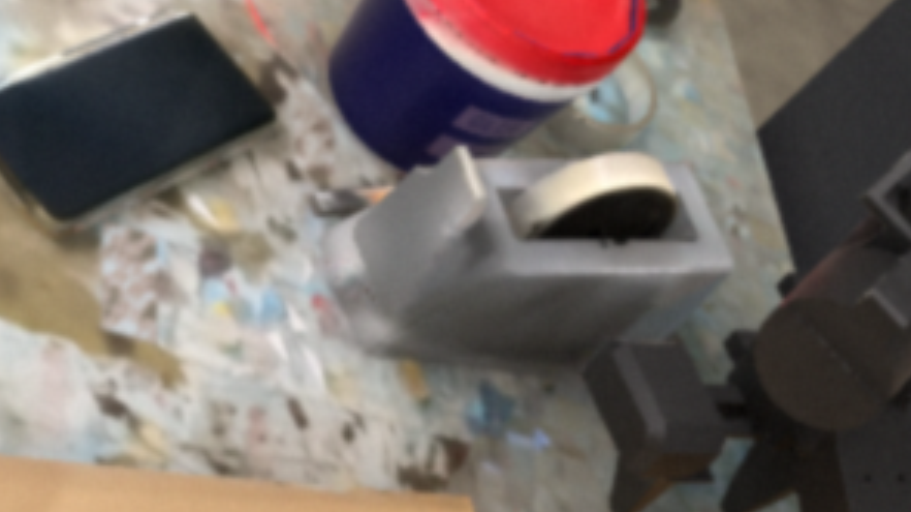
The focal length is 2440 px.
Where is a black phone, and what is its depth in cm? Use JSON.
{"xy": [88, 107], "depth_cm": 116.8}
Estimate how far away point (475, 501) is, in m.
1.15
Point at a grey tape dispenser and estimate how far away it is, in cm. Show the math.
Pixel: (385, 274)
Edge pixels: (322, 257), (721, 242)
Apparent size = sqrt((721 - 322)^2 + (257 - 242)^2) = 399 px
Physical size: about 20.6 cm
Distance = focal length * physical size / apparent size = 2440 * 20.6 / 399 = 126.0 cm
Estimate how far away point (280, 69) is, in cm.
125.7
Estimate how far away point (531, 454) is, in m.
1.19
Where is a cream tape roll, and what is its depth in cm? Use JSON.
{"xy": [593, 209], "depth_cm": 117.1}
